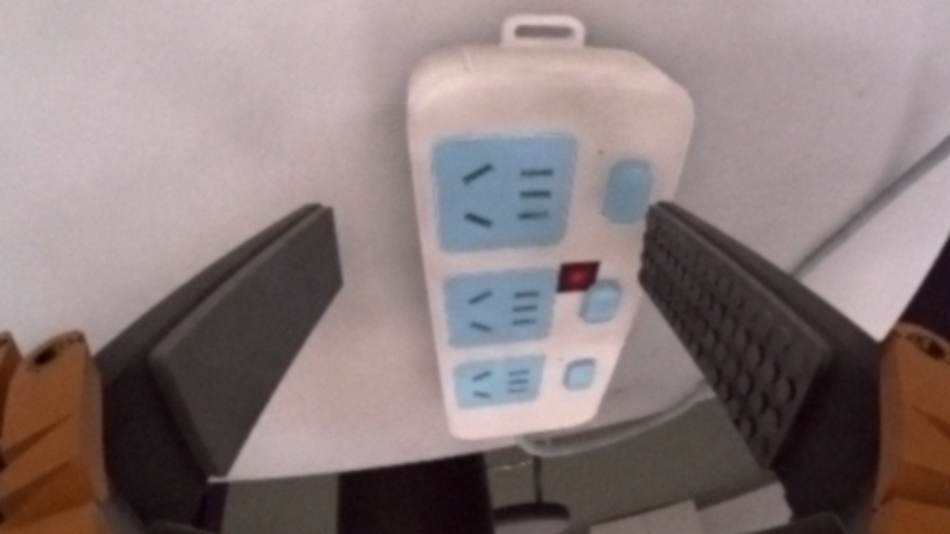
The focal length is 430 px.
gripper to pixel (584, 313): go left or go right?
Right.
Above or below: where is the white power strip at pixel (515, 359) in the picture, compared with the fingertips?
Below.
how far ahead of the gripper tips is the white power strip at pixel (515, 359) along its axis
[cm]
2.3 centimetres.
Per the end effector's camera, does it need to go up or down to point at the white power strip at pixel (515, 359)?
Down.
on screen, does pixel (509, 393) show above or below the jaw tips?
Below.
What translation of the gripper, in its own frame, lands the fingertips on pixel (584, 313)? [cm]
3.1 centimetres to the right; 3.3 centimetres down; 1.6 centimetres forward.
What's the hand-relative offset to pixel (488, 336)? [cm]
0.0 centimetres to the left; 4.2 centimetres down; 1.7 centimetres forward.
